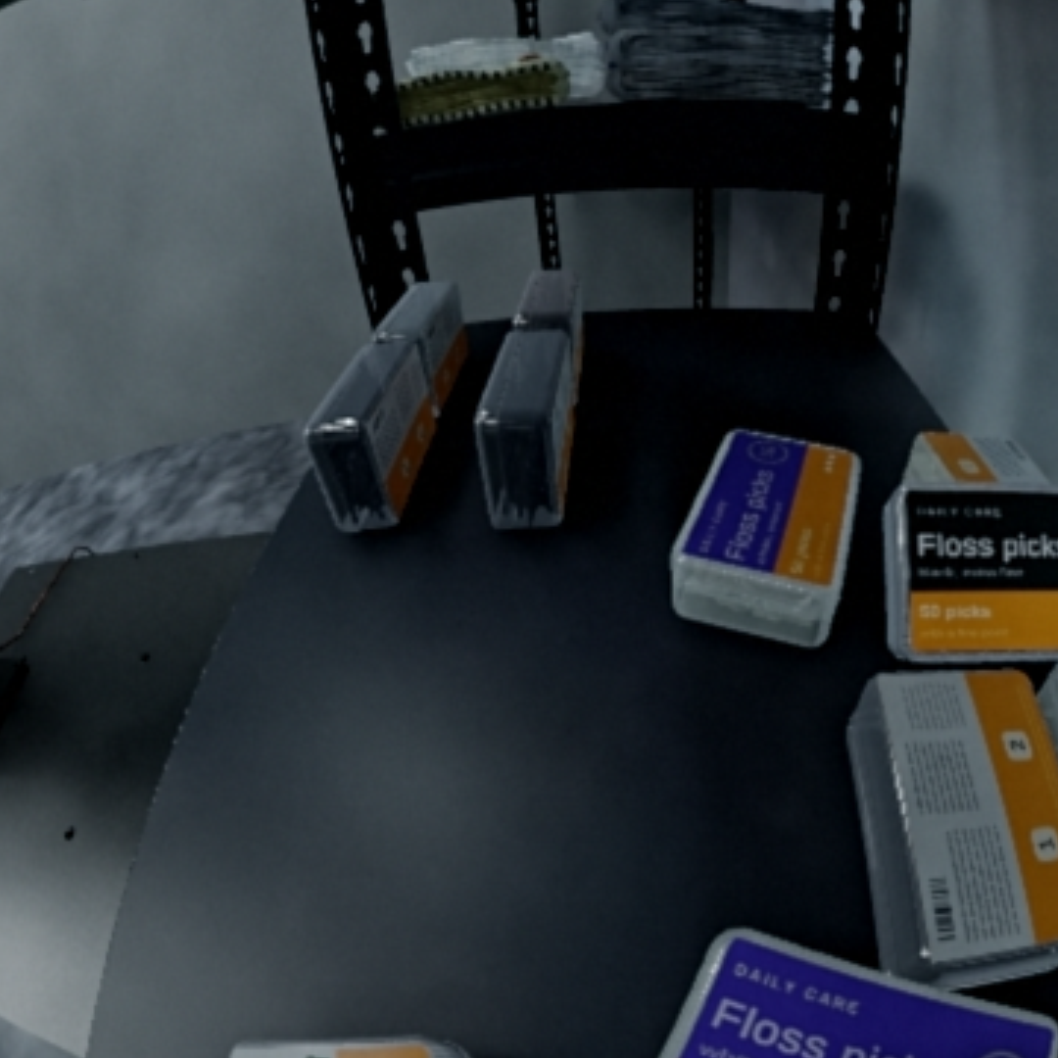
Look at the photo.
Does the floss pick box at x=762, y=506 surpass 0.92 inches in width? -> Yes.
depth from camera for the floss pick box at x=762, y=506
Measure in inches. -> 8.9
